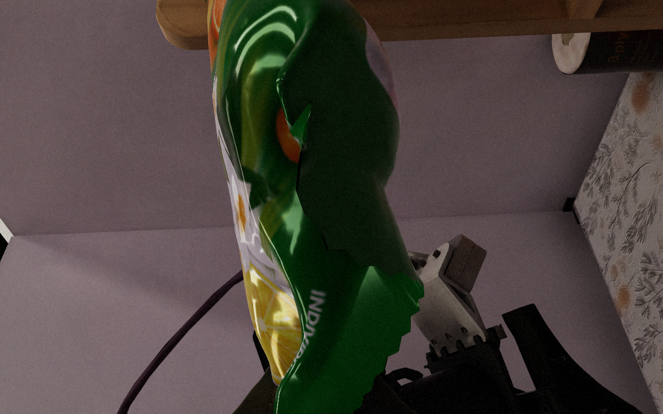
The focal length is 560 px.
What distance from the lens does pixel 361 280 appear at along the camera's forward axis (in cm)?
8.1

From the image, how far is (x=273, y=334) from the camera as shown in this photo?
0.112 meters

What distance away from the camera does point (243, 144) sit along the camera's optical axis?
8.4 cm

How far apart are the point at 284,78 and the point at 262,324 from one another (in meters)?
0.067

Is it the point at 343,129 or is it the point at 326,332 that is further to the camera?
the point at 326,332

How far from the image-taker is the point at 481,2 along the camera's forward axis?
0.365 metres

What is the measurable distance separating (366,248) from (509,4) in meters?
0.349

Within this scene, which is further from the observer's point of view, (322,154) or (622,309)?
(622,309)

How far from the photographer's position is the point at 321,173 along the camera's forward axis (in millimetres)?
60

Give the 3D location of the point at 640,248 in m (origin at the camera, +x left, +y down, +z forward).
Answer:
(-0.381, 0.051, 0.693)

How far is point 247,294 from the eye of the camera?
0.381ft

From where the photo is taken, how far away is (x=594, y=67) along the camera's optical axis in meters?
0.611

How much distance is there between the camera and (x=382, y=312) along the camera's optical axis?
7.9 cm

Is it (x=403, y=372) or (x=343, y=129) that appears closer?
(x=343, y=129)

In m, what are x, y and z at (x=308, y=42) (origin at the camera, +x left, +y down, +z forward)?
(0.003, -0.018, 0.062)

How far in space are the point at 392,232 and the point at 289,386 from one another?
0.042 meters
